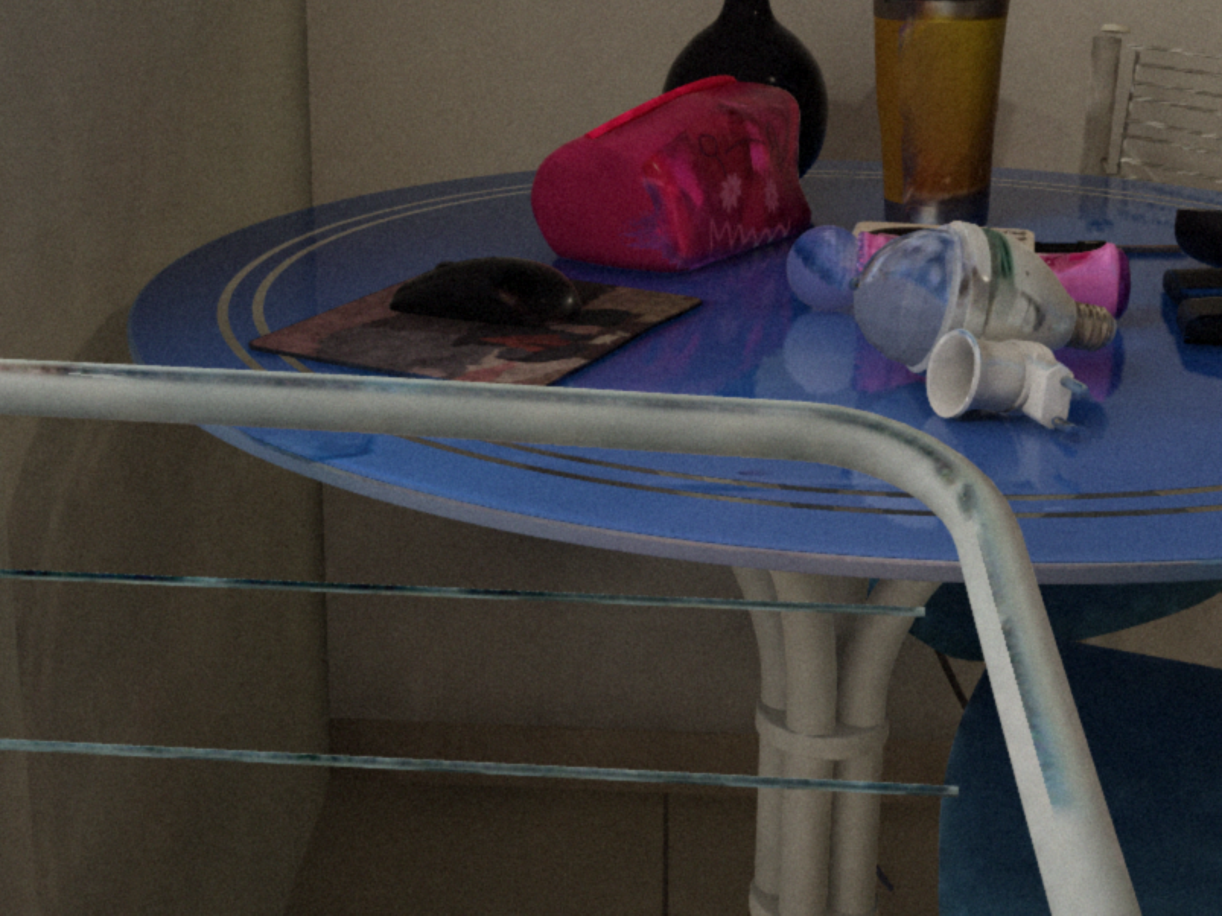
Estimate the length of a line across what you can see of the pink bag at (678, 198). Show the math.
Real size ≈ 11.5 cm
Edges: (645, 102), (702, 266)
Apparent size = √((702 - 645)² + (266 - 102)²) = 174 px
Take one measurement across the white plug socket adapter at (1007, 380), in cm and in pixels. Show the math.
Real size ≈ 3.6 cm
Edges: (1003, 413), (1014, 339)
Apparent size = √((1014 - 1003)² + (413 - 339)²) = 75 px
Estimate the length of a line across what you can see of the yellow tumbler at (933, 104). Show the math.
Real size ≈ 8.2 cm
Edges: (876, 103), (997, 107)
Apparent size = √((997 - 876)² + (107 - 103)²) = 121 px
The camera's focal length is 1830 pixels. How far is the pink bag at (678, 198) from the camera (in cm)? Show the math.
Distance from the camera = focal length × real size / apparent size = 1830 × 11.5 / 174 = 120.9 cm
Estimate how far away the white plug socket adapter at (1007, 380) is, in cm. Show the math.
Distance from the camera = focal length × real size / apparent size = 1830 × 3.6 / 75 = 87.8 cm
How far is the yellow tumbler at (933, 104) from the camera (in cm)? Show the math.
Distance from the camera = focal length × real size / apparent size = 1830 × 8.2 / 121 = 124.0 cm
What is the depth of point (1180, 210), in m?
1.159
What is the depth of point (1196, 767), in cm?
115.2
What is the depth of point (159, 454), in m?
1.354
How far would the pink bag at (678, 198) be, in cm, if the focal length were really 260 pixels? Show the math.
Distance from the camera = focal length × real size / apparent size = 260 × 11.5 / 174 = 17.2 cm
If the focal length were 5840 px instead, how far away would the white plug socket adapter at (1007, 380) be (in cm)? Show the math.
Distance from the camera = focal length × real size / apparent size = 5840 × 3.6 / 75 = 280.3 cm
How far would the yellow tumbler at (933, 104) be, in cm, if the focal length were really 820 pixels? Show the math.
Distance from the camera = focal length × real size / apparent size = 820 × 8.2 / 121 = 55.6 cm
